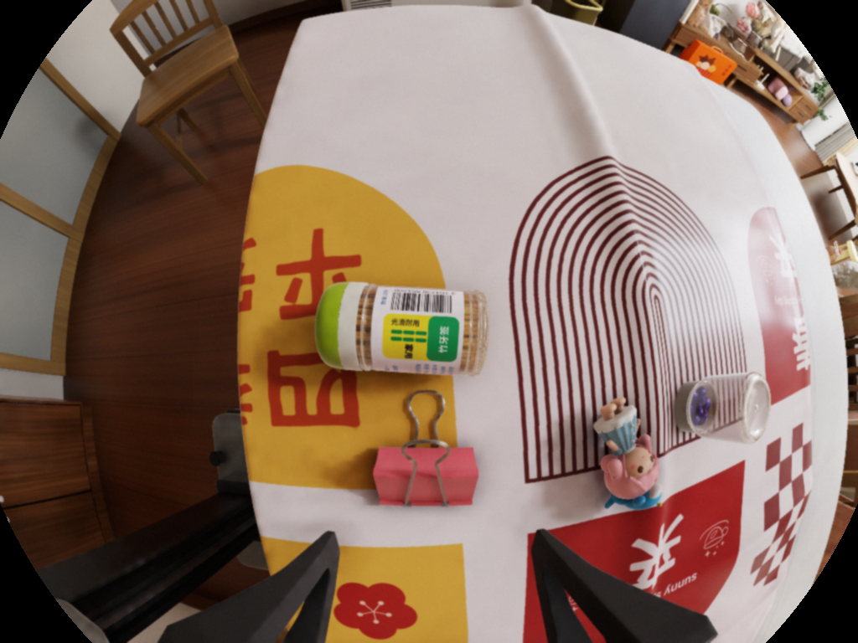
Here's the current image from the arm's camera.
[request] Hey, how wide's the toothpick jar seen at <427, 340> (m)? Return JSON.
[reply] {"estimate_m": 0.039}
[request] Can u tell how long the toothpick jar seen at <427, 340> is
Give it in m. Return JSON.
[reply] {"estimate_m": 0.056}
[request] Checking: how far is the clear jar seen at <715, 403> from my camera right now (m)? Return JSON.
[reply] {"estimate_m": 0.126}
